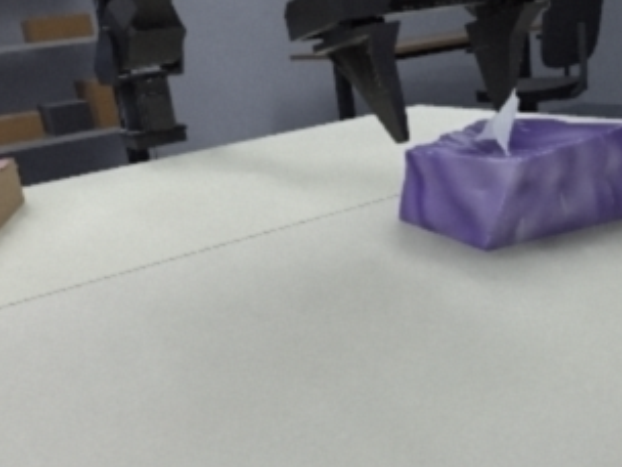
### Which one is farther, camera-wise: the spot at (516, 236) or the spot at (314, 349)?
spot at (516, 236)

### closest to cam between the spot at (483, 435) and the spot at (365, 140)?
spot at (483, 435)

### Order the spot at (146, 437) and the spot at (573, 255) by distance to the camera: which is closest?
spot at (146, 437)

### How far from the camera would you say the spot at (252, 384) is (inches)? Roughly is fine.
11

